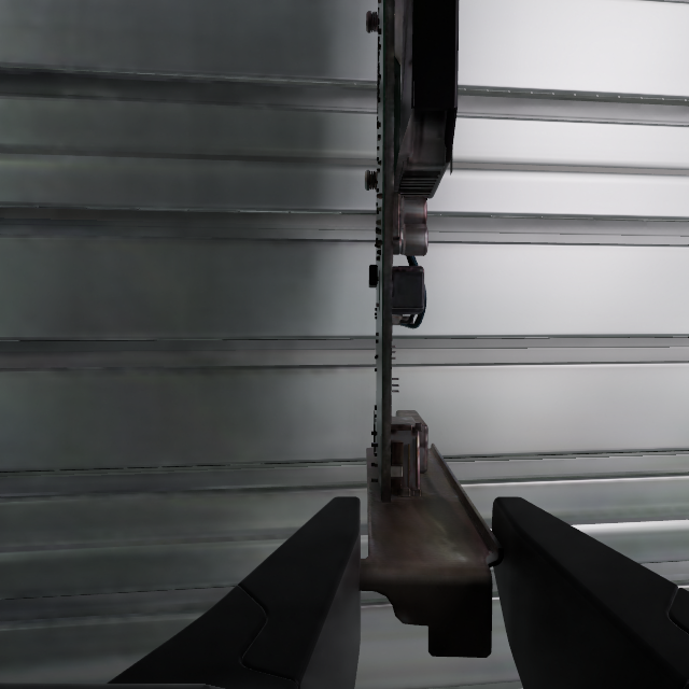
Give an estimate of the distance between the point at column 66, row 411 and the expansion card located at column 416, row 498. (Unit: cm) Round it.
12cm
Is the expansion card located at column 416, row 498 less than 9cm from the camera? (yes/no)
No
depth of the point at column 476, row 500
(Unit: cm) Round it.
22cm
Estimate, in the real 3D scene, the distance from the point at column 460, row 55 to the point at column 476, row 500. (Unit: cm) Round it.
14cm
